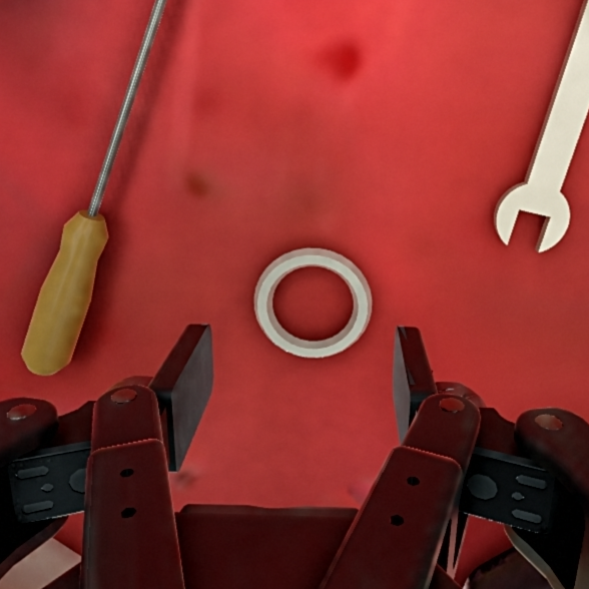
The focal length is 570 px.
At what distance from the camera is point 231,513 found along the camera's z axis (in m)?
0.097

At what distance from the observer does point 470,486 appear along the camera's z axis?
0.378 feet

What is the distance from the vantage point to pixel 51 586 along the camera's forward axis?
0.278 feet

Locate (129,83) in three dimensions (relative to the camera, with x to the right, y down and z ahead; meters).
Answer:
(-0.050, -0.065, 0.173)

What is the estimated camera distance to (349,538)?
0.082 m

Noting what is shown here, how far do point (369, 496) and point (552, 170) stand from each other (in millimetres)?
131

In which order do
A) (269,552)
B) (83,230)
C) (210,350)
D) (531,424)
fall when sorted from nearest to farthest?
(269,552) < (531,424) < (210,350) < (83,230)

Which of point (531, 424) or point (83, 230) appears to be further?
point (83, 230)

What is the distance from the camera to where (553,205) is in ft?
0.583

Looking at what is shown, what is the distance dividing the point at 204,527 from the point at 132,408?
0.114ft

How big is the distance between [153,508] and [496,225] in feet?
0.459

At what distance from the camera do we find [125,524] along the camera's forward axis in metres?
0.085

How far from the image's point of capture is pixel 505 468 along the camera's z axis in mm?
110

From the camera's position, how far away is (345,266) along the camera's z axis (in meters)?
0.191

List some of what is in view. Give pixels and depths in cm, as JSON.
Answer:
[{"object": "off-white ring", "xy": [272, 272], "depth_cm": 19.4}, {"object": "combination wrench", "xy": [543, 178], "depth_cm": 17.5}, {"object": "small screwdriver", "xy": [69, 275], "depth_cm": 19.2}]

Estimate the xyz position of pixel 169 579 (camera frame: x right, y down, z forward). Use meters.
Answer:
(-0.015, 0.035, 0.076)

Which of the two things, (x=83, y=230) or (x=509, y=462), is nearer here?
(x=509, y=462)
